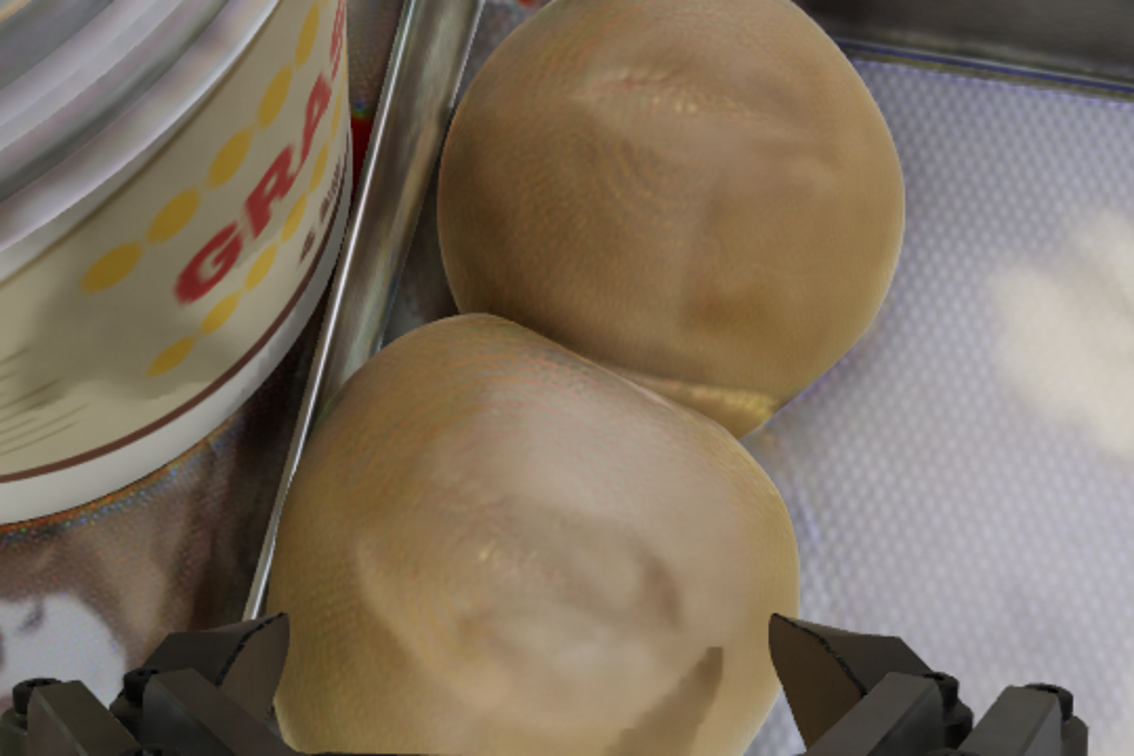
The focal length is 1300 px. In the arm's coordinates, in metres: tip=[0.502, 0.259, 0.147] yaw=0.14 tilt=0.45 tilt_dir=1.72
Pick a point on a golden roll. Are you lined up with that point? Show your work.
Golden roll: pixel (765, 219)
Spot straight below the gripper: (524, 657)
Offset right in the image ≈ 0.048 m
Offset up in the image ≈ 0.080 m
Image right, in the arm's axes = (cos(yaw), sin(yaw)) = (cos(0.14), sin(0.14)) = (0.990, 0.140)
Image up, in the arm's axes = (-sin(yaw), cos(yaw)) = (-0.140, 0.990)
Move = offset right · image right + offset up · image up = 0.048 · (0.990, 0.140) + 0.080 · (-0.140, 0.990) = (0.036, 0.086) m
Goal = tip + move = (0.502, 0.259) + (0.036, 0.086) = (0.538, 0.345) m
Distance to move = √(0.036² + 0.086²) = 0.093 m
Lined up (within 0.02 m)? 0.093 ≥ 0.02, so no
